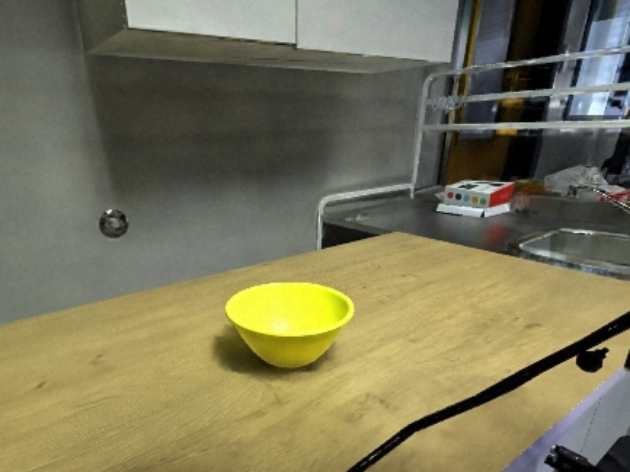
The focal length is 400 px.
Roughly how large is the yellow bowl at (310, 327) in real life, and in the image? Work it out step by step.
Actual span ≈ 13.1 cm
Edges: (234, 324), (343, 324)
Span in the image = 343 - 234 = 109 px
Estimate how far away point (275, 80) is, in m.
1.229
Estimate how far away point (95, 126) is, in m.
0.978
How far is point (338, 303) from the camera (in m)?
0.563
